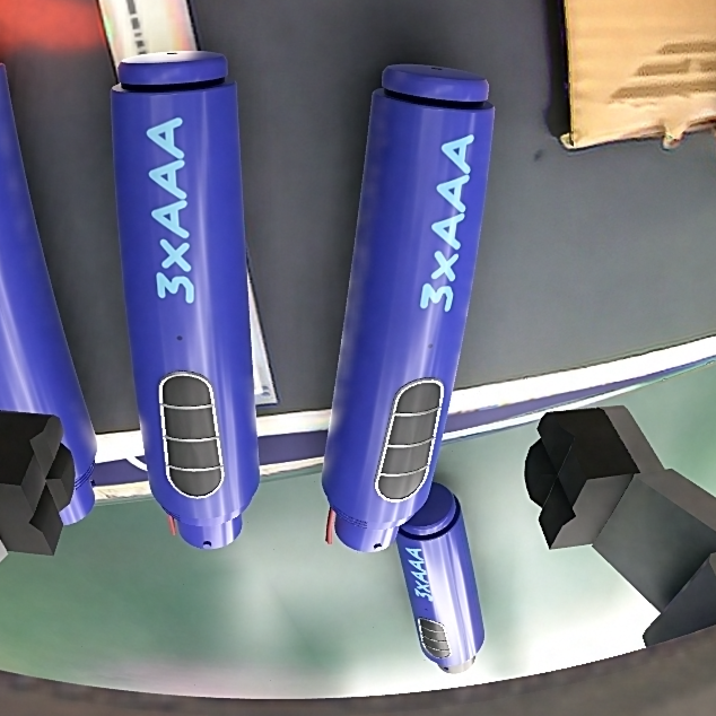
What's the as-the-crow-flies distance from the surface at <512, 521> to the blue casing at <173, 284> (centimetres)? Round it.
~24 cm
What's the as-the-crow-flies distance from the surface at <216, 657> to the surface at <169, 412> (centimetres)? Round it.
~30 cm
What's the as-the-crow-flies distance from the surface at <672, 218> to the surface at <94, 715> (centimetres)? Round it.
~22 cm
